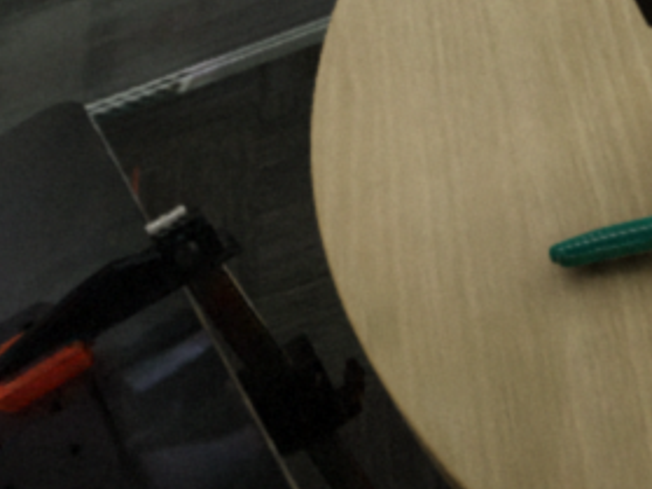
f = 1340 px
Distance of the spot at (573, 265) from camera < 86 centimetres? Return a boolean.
True
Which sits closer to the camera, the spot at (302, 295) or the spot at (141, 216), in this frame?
The spot at (141, 216)
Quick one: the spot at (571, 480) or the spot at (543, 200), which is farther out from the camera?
The spot at (543, 200)
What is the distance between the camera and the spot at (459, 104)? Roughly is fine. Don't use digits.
Sixty-one centimetres
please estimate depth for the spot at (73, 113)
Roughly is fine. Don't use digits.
Sixty-five centimetres
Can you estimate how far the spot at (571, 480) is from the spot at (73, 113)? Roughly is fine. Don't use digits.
Thirty-two centimetres
